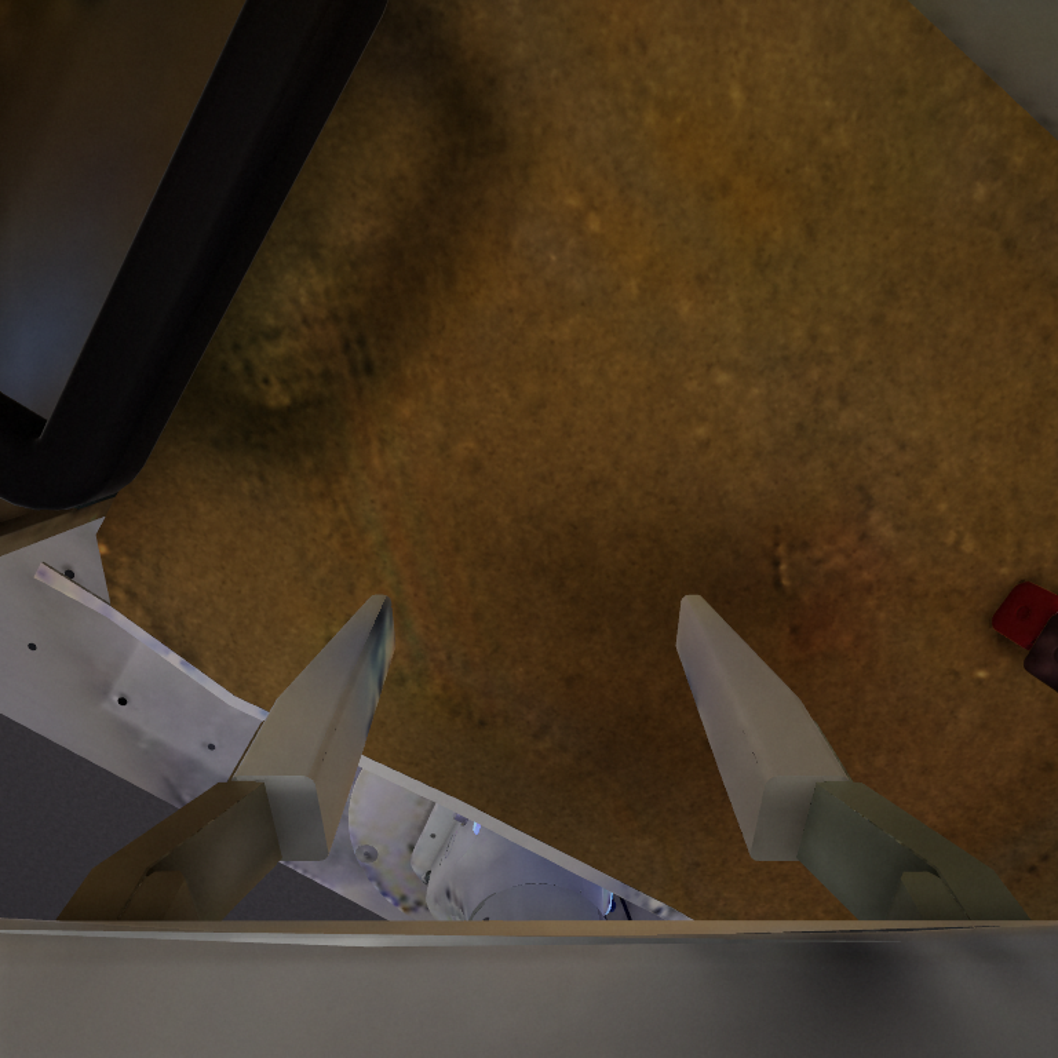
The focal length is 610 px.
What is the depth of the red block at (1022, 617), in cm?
33.0
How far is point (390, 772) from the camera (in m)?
0.401
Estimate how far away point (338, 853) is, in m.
0.677
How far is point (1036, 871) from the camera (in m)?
0.413
